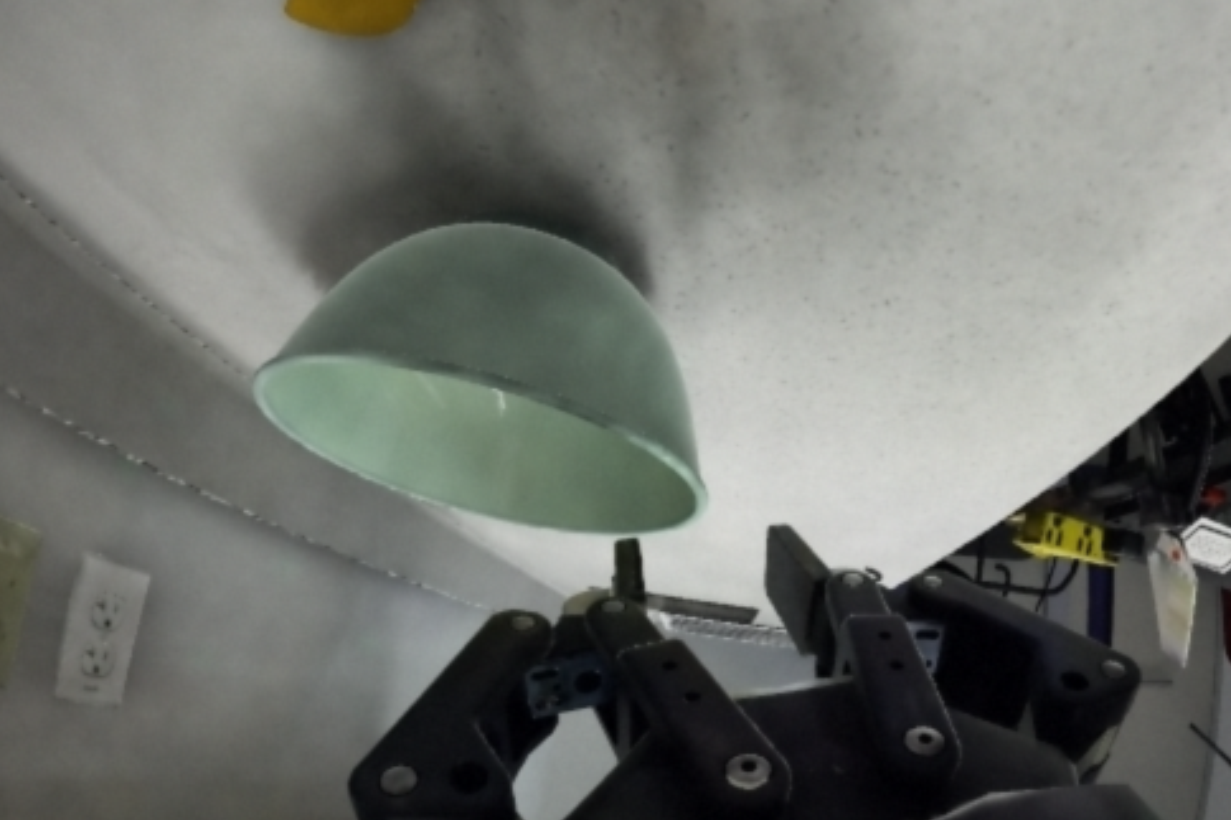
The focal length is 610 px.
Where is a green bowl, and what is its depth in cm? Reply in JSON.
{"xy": [511, 397], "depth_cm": 29.2}
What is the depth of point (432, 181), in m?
0.204
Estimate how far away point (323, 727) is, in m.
0.627
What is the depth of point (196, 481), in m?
0.426
